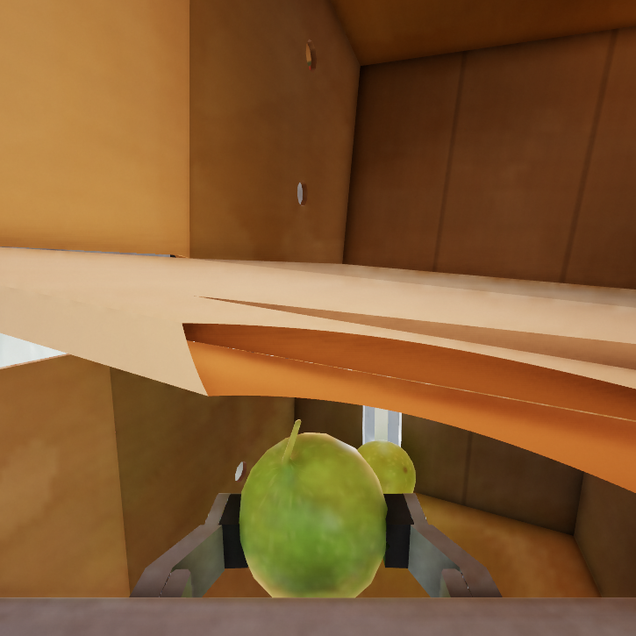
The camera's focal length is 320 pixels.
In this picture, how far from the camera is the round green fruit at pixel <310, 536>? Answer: approx. 95 millimetres
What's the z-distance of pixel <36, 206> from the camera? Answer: approx. 77 millimetres
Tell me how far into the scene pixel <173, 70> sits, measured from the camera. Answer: approx. 105 millimetres
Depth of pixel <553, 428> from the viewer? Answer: approx. 17 millimetres
